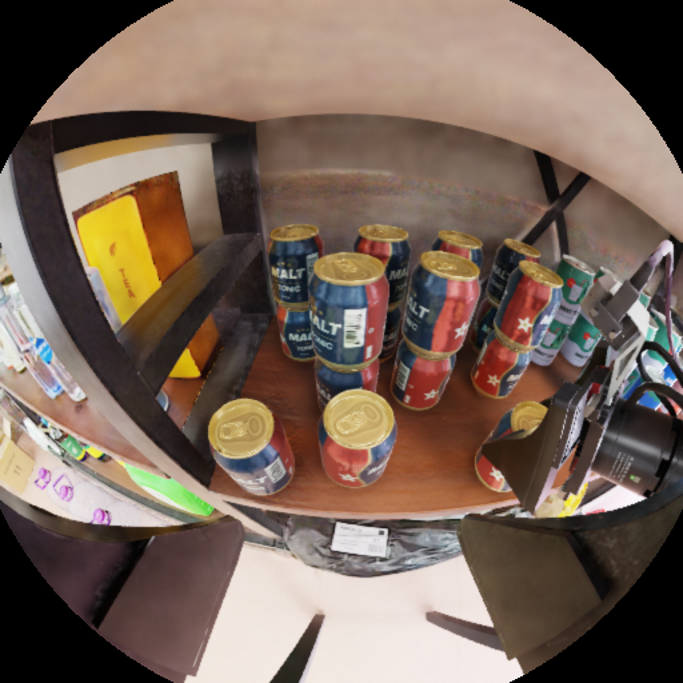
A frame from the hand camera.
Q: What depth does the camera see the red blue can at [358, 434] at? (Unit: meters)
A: 0.185 meters.
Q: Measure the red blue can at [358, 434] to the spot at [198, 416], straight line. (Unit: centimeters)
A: 21.6 centimeters.
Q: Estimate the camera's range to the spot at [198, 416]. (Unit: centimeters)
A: 28.4 centimeters.
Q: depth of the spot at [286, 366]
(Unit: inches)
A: 14.1 inches.
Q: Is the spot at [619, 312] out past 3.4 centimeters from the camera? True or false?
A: True.
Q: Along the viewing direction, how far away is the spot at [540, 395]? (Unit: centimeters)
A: 30.7 centimeters.
